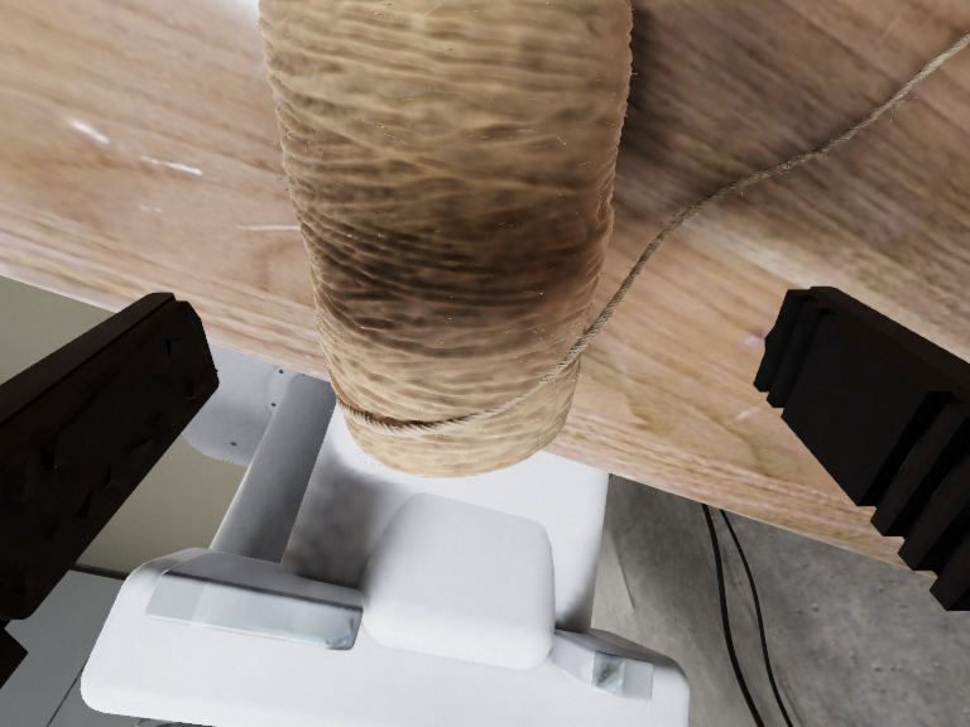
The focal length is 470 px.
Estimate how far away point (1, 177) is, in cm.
13.7
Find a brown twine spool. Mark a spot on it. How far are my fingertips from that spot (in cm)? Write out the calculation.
Where the fingertips would meet: pixel (492, 340), depth: about 6.9 cm
Brown twine spool: pixel (500, 163), depth: about 7.3 cm
Ahead = object depth - fingertip depth = 7.3 - 6.9 = 0.4 cm
Right of the fingertips: about 0.1 cm
Down from the fingertips: about -2.8 cm
Total distance = sqrt(ahead^2 + right^2 + down^2) = sqrt(0.4^2 + 0.1^2 + (-2.8)^2) = 2.8 cm
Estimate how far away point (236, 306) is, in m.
0.16
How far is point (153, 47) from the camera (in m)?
0.12
